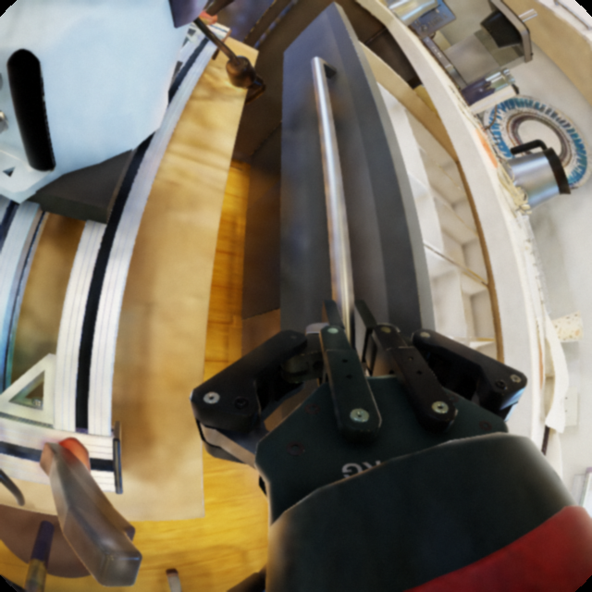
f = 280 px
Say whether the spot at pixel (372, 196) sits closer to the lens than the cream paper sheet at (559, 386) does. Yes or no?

Yes.

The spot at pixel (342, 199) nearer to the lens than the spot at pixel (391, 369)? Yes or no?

No.

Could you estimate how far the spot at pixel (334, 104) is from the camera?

The spot at pixel (334, 104) is at a depth of 24.6 cm.

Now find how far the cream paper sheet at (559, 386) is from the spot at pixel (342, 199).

From the spot at pixel (342, 199) to the cream paper sheet at (559, 386) it is 62.2 cm.

